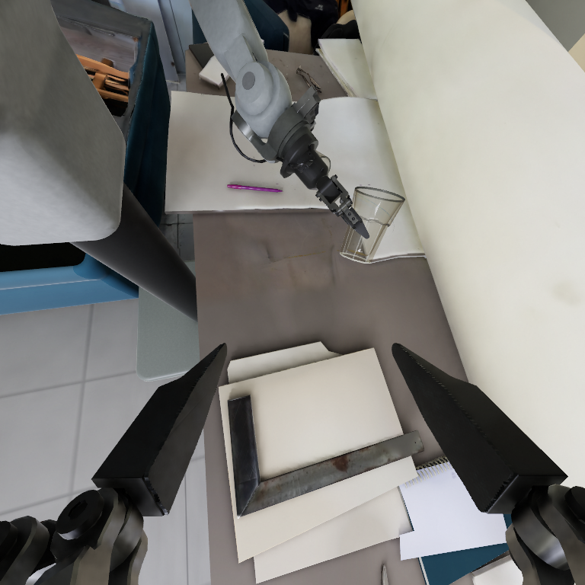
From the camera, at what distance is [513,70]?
36.6 cm

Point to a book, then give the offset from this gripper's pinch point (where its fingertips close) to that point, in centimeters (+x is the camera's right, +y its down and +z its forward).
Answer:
(442,569), offset (24.6, 44.3, 22.7)

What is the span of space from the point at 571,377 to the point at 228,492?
0.557 m

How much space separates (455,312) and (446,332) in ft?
0.314

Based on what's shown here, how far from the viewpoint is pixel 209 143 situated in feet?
1.892

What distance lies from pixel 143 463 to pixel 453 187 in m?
0.577

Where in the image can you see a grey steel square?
[245,487]

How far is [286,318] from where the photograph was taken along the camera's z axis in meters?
0.455

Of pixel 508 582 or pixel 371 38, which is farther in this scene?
pixel 371 38

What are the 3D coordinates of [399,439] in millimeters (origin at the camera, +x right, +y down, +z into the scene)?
(207, 284, 387)

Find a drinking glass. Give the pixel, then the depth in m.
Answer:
(386, 205), 0.324 m

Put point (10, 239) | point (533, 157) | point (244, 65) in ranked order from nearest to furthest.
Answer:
1. point (10, 239)
2. point (244, 65)
3. point (533, 157)

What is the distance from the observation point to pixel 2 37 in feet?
0.451

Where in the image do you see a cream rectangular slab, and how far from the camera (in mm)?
(308, 413), 379 mm

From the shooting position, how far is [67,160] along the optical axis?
198 mm

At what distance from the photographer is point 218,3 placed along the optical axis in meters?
0.297

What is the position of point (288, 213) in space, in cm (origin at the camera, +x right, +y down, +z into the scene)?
(-1.2, -21.8, 55.2)

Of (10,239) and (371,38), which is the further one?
(371,38)

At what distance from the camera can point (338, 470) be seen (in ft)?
1.161

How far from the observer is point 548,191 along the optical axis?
317 millimetres

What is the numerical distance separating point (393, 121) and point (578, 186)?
0.440 m
